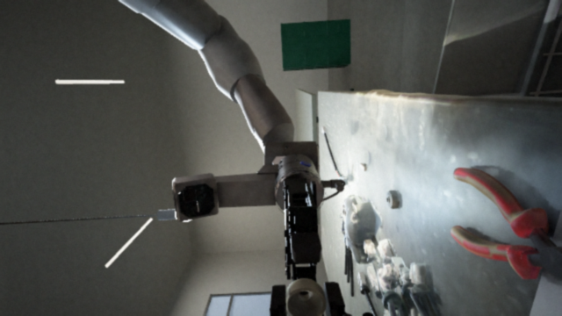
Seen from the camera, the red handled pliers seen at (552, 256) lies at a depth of 163 millimeters.
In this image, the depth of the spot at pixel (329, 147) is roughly 1020 millimeters.
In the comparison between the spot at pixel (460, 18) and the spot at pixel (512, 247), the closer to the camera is the spot at pixel (512, 247).
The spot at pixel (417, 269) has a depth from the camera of 349 millimeters.
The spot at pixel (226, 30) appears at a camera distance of 520 millimeters.
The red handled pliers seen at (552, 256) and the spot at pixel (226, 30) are 537 millimeters apart.
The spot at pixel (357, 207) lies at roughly 570 millimeters from the camera.
